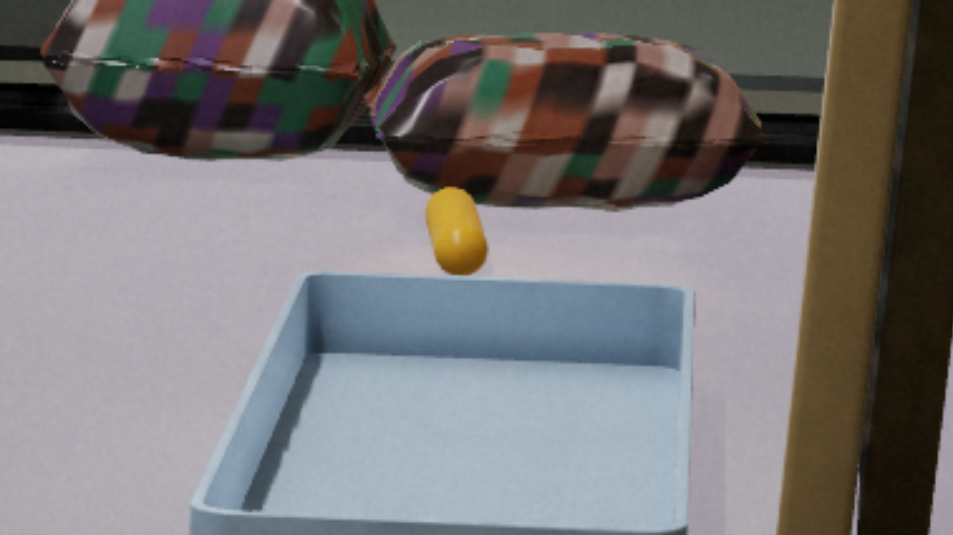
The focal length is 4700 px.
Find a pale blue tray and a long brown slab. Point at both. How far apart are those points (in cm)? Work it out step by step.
Pale blue tray: at (434, 478), depth ≈ 97.7 cm
Long brown slab: at (866, 34), depth ≈ 85.8 cm
Offset across the image ≈ 10.3 cm
Depth offset = 97.7 - 85.8 = 11.9 cm
Straight-line distance = √(offset across the image² + depth offset²) = √(10.3² + 11.9²) = 15.7 cm
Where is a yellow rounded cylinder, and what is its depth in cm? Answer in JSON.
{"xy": [460, 218], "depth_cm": 121.0}
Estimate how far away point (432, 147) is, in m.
1.276
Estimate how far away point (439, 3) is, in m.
1.724
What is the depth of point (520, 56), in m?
1.285
